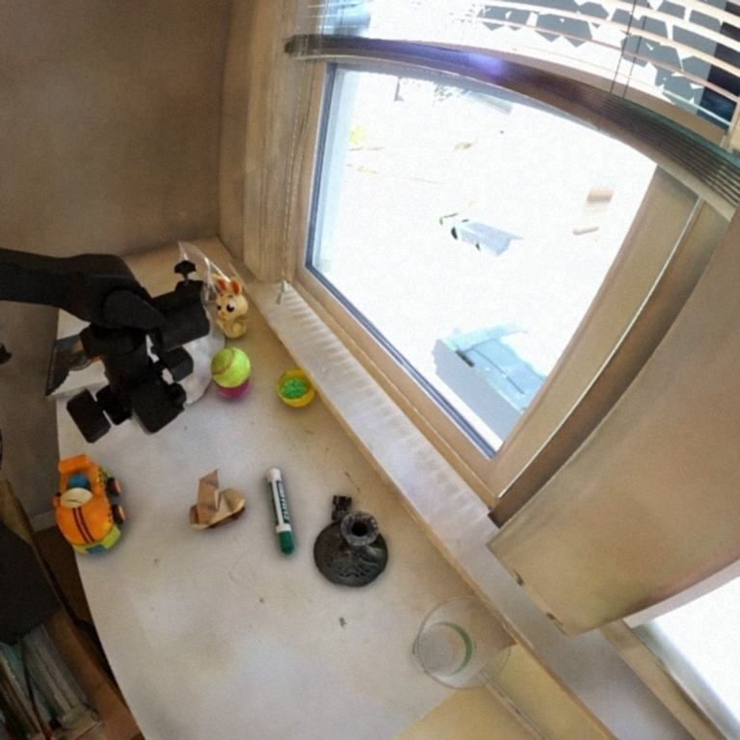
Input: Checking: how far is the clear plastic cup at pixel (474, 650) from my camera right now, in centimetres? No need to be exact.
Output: 32 cm
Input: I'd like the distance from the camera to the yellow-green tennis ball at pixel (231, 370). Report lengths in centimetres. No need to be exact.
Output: 53 cm
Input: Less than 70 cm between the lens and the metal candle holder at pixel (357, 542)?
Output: yes
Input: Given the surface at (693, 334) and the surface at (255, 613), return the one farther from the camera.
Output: the surface at (255, 613)
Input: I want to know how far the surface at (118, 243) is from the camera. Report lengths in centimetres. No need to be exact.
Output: 82 cm
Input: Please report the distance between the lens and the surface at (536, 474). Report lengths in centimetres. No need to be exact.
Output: 34 cm
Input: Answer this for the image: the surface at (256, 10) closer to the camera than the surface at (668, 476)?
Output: no
